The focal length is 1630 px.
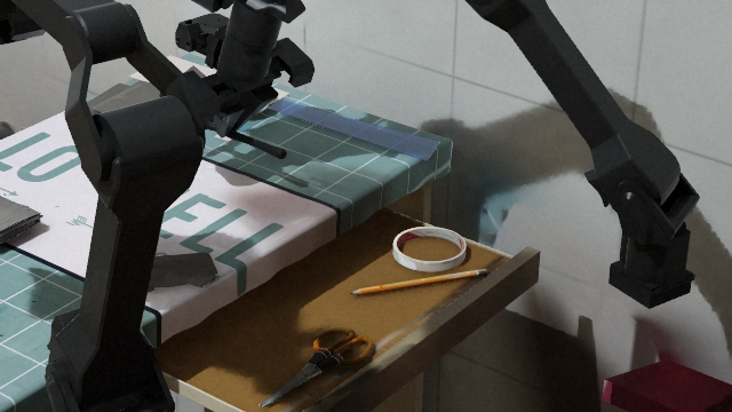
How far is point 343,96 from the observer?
84.57 inches

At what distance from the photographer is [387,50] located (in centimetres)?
207.2

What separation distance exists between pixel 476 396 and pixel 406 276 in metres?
0.38

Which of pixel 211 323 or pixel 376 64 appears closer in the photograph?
pixel 211 323

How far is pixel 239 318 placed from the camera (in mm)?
1802

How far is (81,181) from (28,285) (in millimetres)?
233

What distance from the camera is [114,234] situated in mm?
1194

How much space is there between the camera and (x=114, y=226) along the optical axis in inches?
46.86

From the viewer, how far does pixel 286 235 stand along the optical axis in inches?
70.35

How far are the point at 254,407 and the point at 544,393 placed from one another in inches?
23.03

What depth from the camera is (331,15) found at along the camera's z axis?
2108 mm

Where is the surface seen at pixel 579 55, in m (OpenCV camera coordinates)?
(0.214, -0.151, 1.642)

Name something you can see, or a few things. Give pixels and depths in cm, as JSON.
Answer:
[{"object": "white tape roll", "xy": [413, 231], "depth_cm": 195.6}, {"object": "ruler", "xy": [361, 129], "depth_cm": 201.7}, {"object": "orange handled scissors", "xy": [345, 345], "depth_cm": 174.5}, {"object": "black hammer", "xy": [281, 155], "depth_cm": 184.0}, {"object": "yellow pencil", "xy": [405, 286], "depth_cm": 185.7}]

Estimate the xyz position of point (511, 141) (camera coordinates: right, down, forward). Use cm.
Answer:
(17.9, -7.9, 200.3)

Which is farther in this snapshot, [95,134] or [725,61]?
[725,61]

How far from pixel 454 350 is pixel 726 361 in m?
0.41

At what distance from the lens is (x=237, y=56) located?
180.0cm

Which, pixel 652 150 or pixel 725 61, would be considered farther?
pixel 725 61
